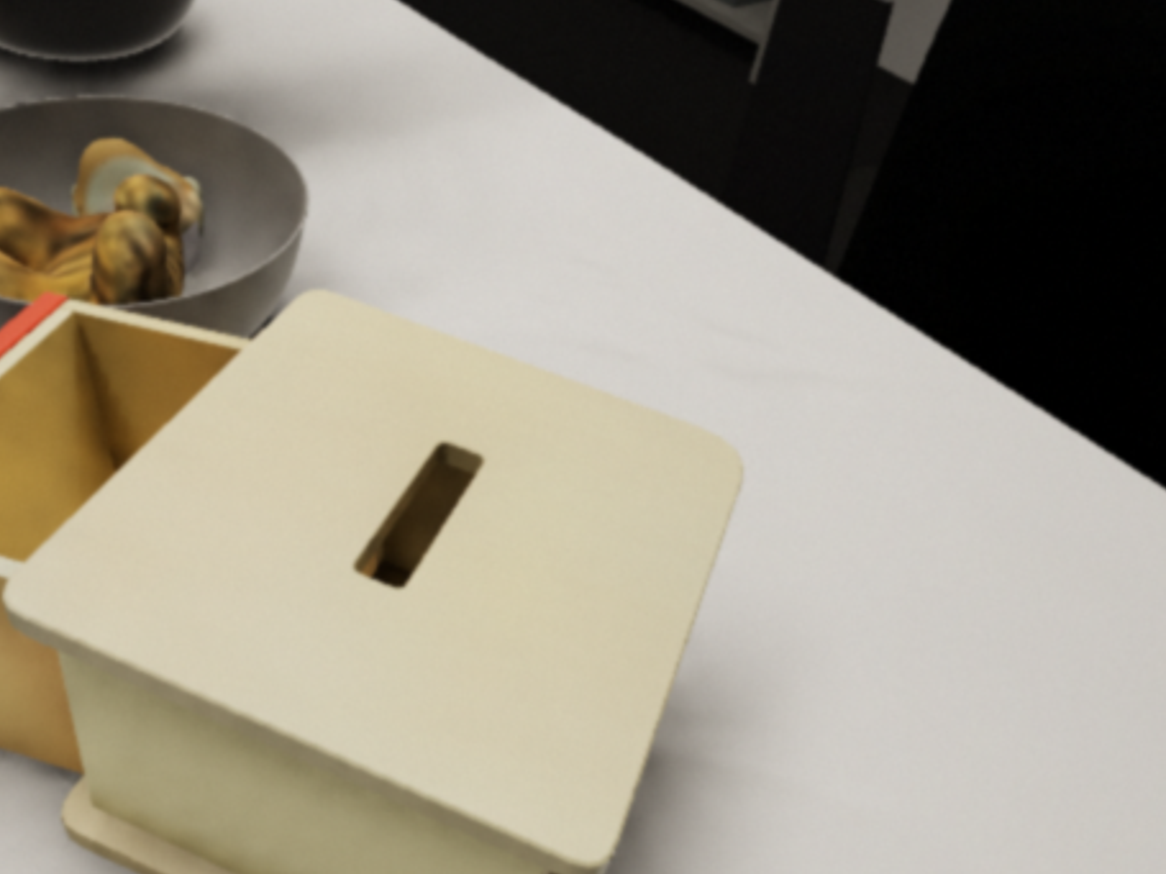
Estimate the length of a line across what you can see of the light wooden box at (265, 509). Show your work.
Real span ≈ 18.2 cm
Edges: (98, 855), (364, 305)
Span in the image = sqrt((364 - 98)^2 + (855 - 305)^2) = 611 px
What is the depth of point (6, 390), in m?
0.345
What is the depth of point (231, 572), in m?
0.273
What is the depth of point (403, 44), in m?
0.778
